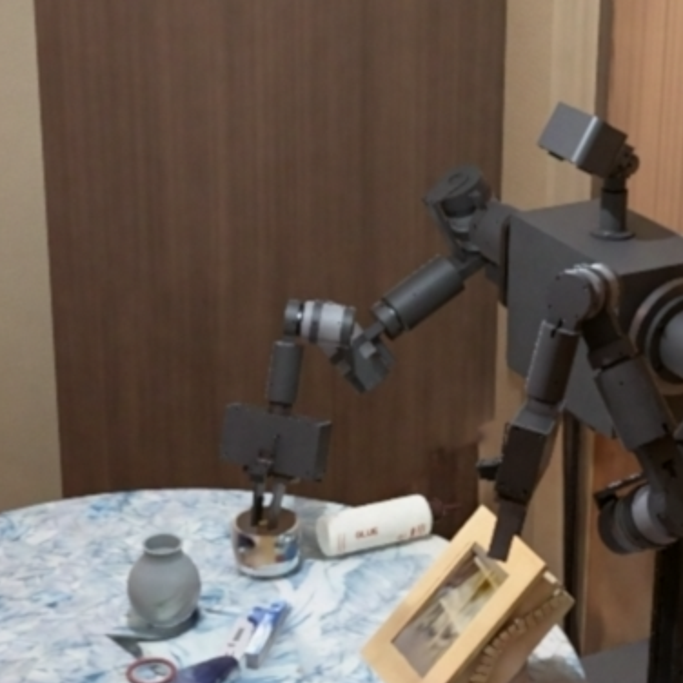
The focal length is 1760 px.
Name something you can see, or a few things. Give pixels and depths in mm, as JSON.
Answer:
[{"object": "grey vase", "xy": [158, 589], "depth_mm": 2460}, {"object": "white glue bottle", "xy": [344, 533], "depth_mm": 2665}]

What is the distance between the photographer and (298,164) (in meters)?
3.199

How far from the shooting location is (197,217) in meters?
3.180

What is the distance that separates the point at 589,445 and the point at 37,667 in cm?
137.5

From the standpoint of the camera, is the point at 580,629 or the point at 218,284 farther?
the point at 580,629

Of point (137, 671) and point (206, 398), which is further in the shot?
point (206, 398)

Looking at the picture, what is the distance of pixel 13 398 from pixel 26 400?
0.024 metres

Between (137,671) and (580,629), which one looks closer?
(137,671)

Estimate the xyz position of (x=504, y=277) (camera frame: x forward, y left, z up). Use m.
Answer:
(2.673, -0.248, 0.098)

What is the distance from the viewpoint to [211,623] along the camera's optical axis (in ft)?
8.266

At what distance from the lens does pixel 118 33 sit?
3.011 m

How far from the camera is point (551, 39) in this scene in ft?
9.976

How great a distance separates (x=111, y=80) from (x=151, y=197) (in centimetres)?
22.8

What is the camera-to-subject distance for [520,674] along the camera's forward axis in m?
2.268

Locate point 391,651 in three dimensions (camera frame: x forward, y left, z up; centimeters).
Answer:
(229.4, -6.5, -39.6)

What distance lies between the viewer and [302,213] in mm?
3238

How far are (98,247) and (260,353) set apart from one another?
381mm

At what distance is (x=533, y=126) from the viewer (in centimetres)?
316.3
